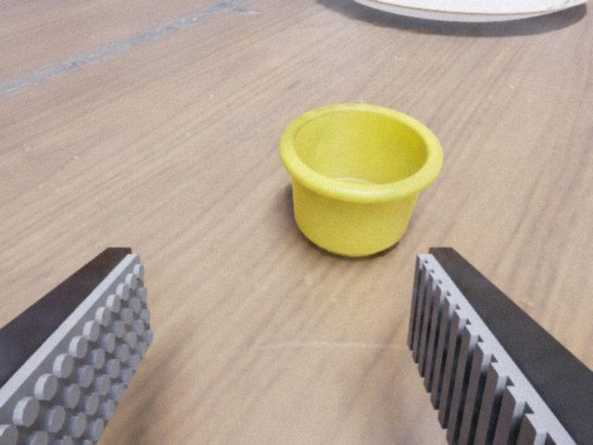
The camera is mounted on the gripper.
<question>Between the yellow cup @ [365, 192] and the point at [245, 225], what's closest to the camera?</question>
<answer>The yellow cup @ [365, 192].</answer>
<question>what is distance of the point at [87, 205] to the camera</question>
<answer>16.9cm.</answer>
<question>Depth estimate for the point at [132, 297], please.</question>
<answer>8.0cm.</answer>
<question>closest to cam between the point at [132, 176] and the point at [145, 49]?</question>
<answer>The point at [132, 176].</answer>
